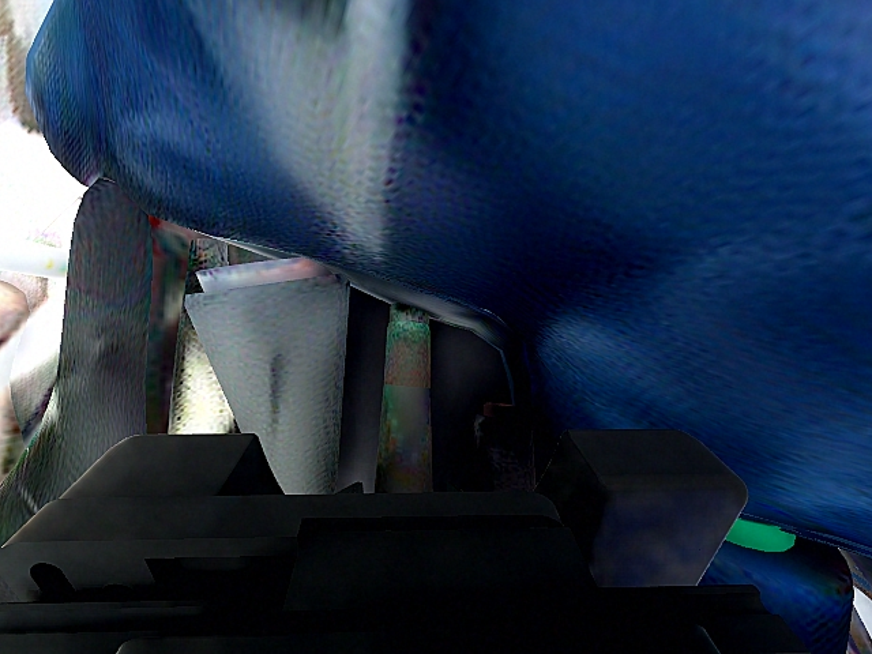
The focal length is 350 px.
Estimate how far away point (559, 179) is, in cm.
7.3
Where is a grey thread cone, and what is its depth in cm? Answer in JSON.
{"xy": [275, 390], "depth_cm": 12.7}
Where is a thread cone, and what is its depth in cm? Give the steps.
Pixel: (414, 462)
Edge pixels: (383, 397), (430, 397)
Span in the image = 430 - 383 = 47 px
Real span ~ 2.0 cm
Depth = focal length * real span / span in the image = 350 * 2.0 / 47 = 14.9 cm
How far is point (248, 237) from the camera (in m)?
0.123
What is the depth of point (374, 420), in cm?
16.7
